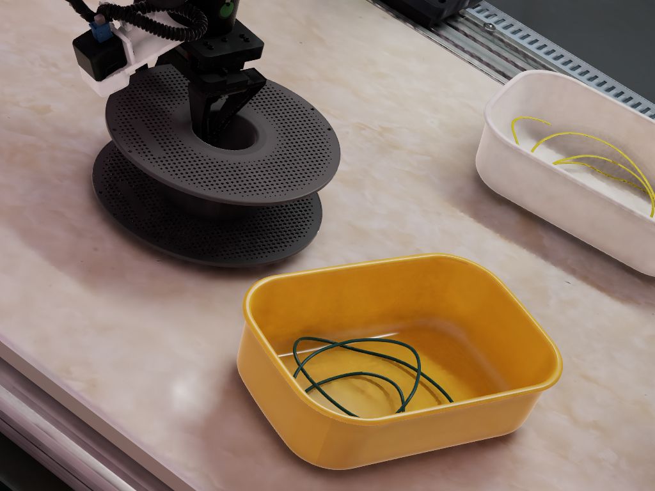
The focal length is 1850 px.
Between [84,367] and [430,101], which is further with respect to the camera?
[430,101]

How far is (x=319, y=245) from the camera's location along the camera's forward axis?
1.584 m

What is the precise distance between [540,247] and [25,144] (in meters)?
0.470

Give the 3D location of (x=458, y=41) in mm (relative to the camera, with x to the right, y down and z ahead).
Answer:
(137, -213, 1935)

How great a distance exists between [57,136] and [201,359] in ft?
0.941

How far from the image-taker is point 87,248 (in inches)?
58.63

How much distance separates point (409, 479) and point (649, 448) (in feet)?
0.747

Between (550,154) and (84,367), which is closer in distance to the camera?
(84,367)

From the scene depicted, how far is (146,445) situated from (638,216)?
1.769ft

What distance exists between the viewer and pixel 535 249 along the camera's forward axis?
1674mm

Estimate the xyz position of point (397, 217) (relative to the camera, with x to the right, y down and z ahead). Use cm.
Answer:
(6.2, -2.5, 165.0)

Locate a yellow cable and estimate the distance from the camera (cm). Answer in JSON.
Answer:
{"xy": [652, 197], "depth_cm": 176.4}

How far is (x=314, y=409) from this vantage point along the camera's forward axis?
52.08 inches

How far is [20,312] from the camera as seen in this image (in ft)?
4.612

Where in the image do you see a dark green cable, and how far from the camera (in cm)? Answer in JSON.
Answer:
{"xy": [359, 373], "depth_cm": 145.5}

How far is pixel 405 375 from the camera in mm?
1475

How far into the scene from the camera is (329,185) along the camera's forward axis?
1659mm

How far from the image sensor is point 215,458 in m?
1.341

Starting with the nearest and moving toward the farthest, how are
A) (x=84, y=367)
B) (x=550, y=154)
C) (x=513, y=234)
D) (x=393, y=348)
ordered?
1. (x=84, y=367)
2. (x=393, y=348)
3. (x=513, y=234)
4. (x=550, y=154)
